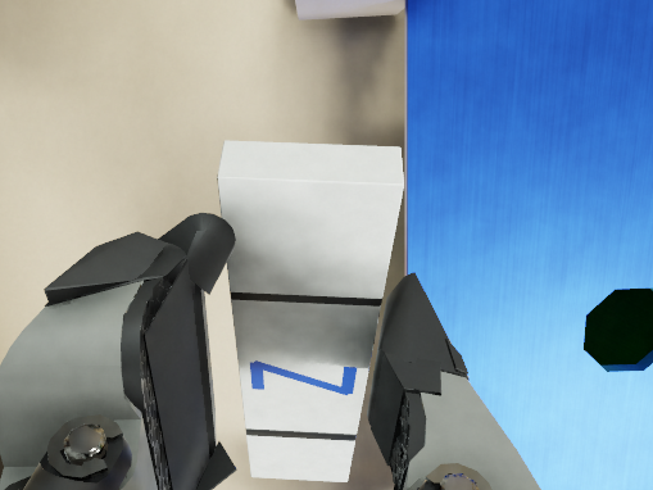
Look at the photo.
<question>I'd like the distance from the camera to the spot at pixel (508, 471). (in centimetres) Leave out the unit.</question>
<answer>9.4</answer>
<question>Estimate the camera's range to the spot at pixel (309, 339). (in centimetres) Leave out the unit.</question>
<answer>12.6</answer>
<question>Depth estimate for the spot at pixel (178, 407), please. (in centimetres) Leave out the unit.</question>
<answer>10.3</answer>
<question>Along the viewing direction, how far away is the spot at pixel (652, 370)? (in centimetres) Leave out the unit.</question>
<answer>20.9</answer>
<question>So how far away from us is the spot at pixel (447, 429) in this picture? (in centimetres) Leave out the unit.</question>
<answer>9.8</answer>
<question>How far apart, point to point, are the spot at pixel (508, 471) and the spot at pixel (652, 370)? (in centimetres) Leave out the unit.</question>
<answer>13.9</answer>
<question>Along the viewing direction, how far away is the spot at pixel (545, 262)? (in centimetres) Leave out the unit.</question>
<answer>19.9</answer>
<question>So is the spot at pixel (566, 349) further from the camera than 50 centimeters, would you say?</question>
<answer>No</answer>
